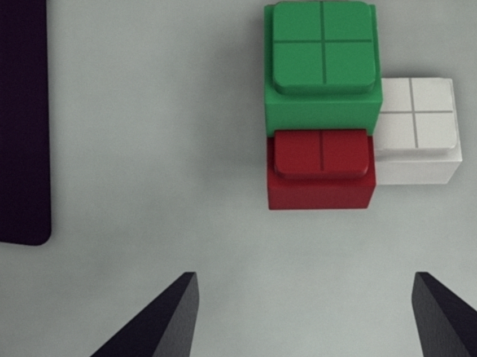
What is the forward (approach-axis) distance from the jaw tips to the green toy brick seen at (313, 89) (inches)?
1.4
For alignment with the spot at (11, 142), is a left correction of the hand required?
yep
Left or right: which way must the jaws travel to line up with the spot at (7, 216)?
left
